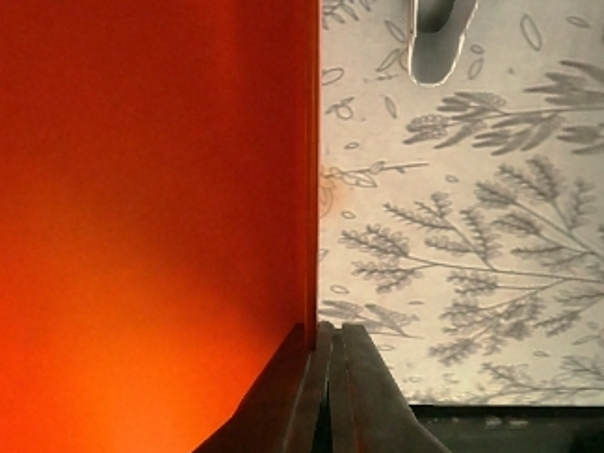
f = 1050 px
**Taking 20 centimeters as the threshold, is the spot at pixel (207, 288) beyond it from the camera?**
No

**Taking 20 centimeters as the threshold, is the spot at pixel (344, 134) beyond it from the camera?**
Yes

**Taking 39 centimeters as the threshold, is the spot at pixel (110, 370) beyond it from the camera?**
No

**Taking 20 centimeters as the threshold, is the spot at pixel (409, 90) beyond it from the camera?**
Yes

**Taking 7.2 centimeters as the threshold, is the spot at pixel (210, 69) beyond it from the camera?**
Yes

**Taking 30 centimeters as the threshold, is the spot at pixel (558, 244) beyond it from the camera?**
Yes

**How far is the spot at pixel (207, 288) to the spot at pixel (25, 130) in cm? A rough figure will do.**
The vector from the spot at pixel (207, 288) to the spot at pixel (25, 130) has a length of 3 centimeters.

